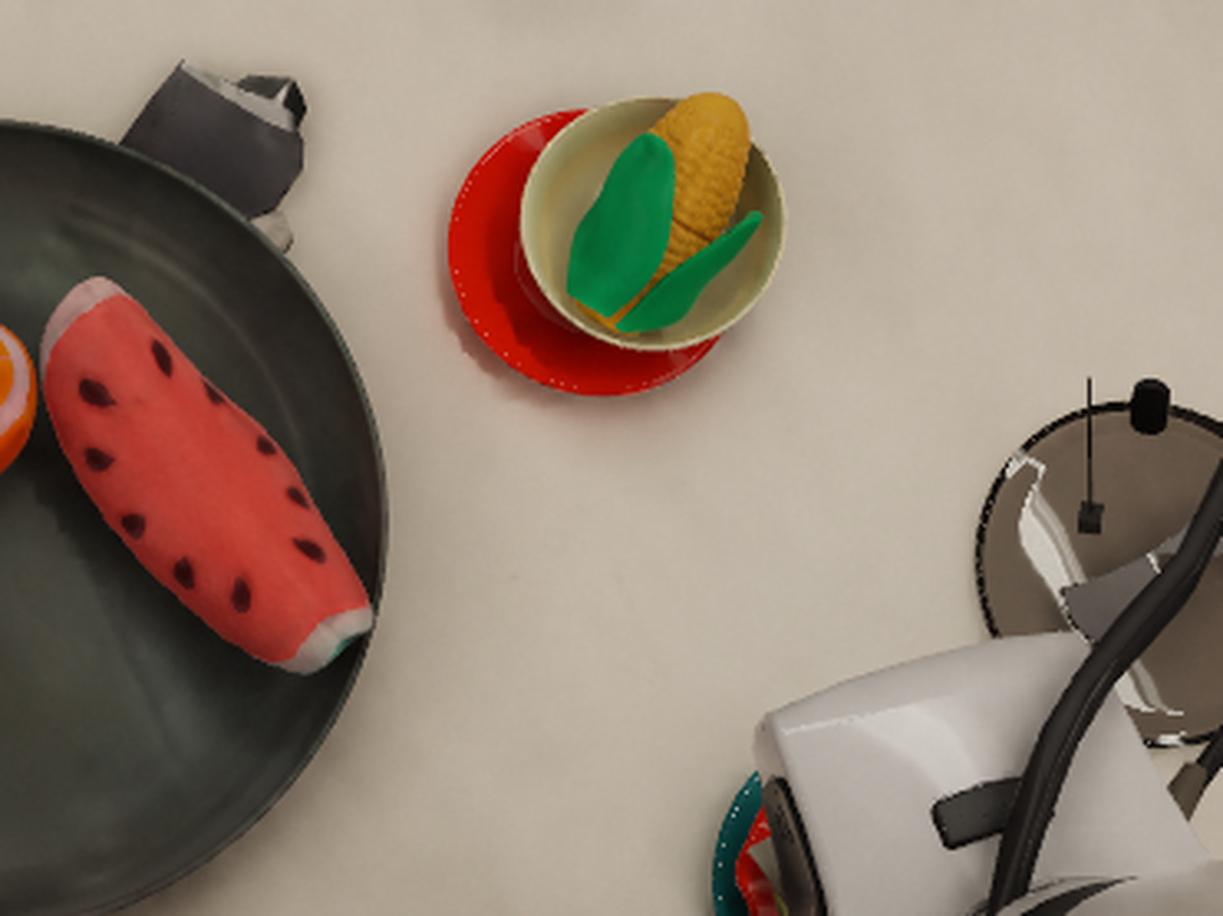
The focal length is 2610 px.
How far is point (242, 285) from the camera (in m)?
0.812
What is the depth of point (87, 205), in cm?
81.7
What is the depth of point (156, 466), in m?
0.761
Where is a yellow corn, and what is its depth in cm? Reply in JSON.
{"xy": [697, 176], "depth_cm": 78.9}
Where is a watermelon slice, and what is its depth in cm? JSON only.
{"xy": [140, 443], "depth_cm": 76.1}
